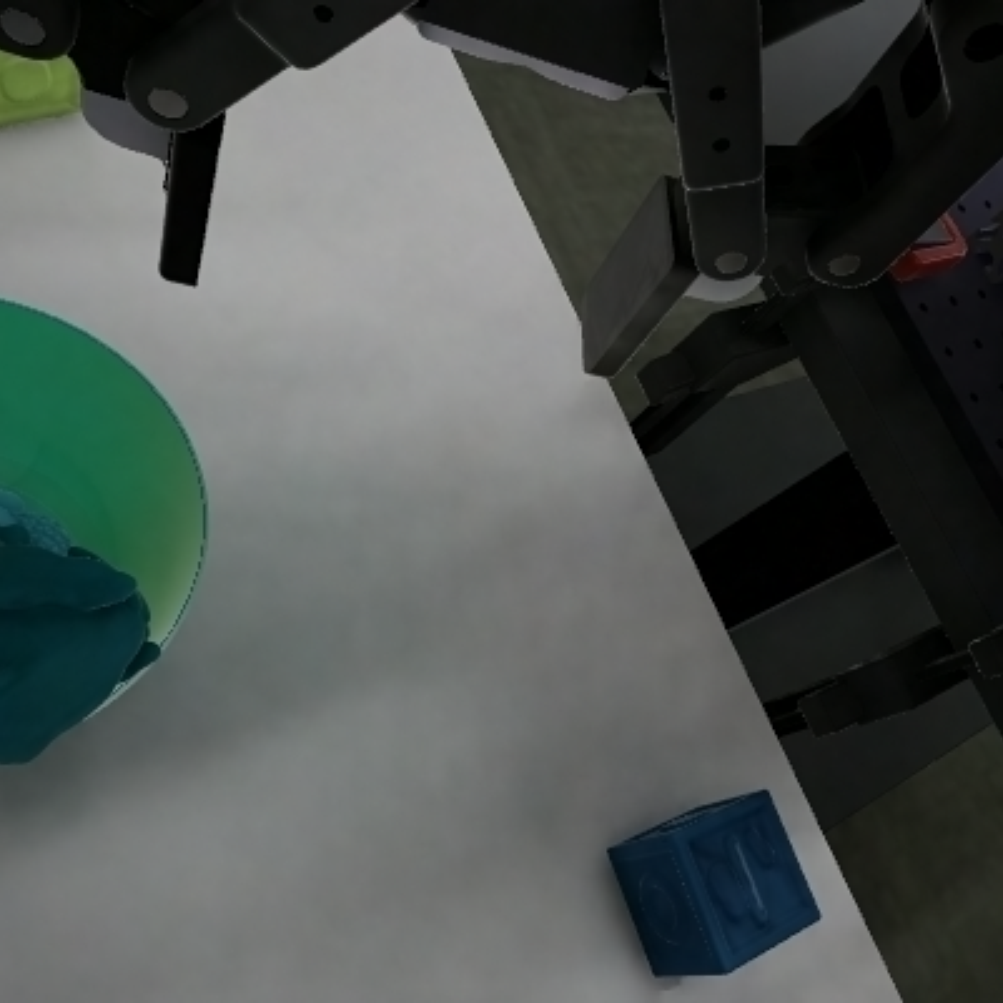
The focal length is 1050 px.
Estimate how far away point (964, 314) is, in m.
0.527
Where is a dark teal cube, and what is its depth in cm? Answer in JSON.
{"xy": [756, 891], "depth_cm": 41.3}
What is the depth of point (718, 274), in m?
0.176
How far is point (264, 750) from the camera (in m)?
0.403
